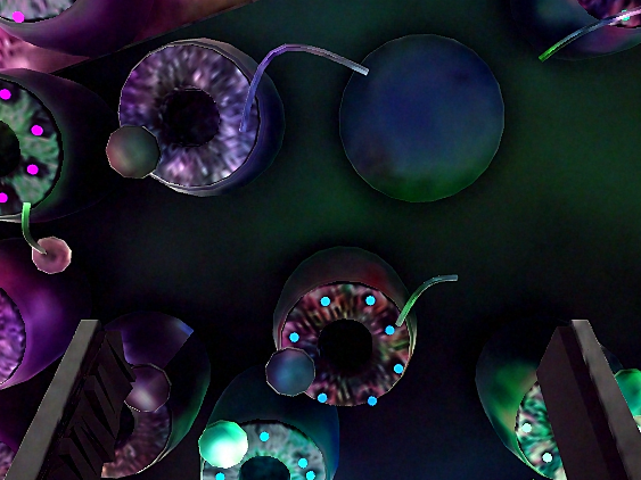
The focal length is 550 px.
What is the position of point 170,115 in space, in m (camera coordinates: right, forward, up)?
(-0.048, 0.177, 0.040)

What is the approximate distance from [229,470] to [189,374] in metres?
0.036

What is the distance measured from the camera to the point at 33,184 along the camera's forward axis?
0.570ft

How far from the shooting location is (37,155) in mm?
172

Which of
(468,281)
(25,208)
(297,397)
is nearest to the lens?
(25,208)

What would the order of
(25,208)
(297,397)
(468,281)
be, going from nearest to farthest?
(25,208), (297,397), (468,281)

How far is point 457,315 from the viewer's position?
0.226m

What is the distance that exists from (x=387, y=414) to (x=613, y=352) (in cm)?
9.8

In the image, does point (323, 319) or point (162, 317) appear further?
point (162, 317)

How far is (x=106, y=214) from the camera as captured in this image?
8.78 inches

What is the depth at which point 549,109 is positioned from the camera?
8.26 inches

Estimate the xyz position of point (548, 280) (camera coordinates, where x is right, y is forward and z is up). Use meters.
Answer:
(0.093, 0.222, -0.016)

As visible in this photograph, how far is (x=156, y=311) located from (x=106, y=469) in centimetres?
6.3

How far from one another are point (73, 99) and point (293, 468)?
0.143 metres

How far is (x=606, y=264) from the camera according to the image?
220 mm

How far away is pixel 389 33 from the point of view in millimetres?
207

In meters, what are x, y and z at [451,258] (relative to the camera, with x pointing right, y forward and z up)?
(0.053, 0.221, -0.008)

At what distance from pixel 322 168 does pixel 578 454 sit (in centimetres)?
14.0

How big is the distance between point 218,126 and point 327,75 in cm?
5.5

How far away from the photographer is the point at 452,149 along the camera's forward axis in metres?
0.193

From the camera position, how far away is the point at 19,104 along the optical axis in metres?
0.169

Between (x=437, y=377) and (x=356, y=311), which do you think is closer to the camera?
(x=356, y=311)
